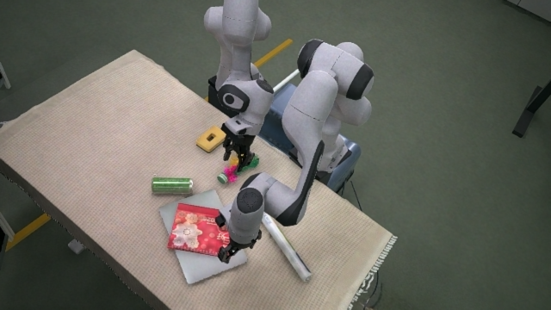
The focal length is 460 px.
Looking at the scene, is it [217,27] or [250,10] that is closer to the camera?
[250,10]

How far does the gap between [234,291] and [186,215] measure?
310 mm

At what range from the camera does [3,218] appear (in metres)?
2.096

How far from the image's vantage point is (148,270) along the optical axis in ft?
4.894

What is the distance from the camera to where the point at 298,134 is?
119.3 centimetres

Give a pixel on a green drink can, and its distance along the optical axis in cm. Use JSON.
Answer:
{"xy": [156, 184], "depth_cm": 162.3}

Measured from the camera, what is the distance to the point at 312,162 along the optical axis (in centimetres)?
120.9

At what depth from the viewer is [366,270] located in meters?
1.606

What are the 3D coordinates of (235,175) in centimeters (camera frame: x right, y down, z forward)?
(-15.3, 7.7, 175.9)

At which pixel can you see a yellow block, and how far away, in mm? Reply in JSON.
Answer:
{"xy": [204, 144], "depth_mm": 1791}

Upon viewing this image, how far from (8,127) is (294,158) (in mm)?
1100

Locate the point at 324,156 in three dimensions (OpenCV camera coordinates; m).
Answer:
(0.185, 0.005, 1.752)

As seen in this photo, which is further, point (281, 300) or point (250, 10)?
point (281, 300)

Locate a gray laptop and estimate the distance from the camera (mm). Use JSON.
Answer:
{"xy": [194, 273], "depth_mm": 1494}

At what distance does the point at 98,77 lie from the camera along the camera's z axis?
77.02 inches

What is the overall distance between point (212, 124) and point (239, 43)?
521mm

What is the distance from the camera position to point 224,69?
6.197 feet

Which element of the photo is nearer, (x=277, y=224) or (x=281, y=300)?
(x=281, y=300)

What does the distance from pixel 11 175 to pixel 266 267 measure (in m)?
1.000

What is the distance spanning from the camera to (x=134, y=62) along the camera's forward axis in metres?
2.039
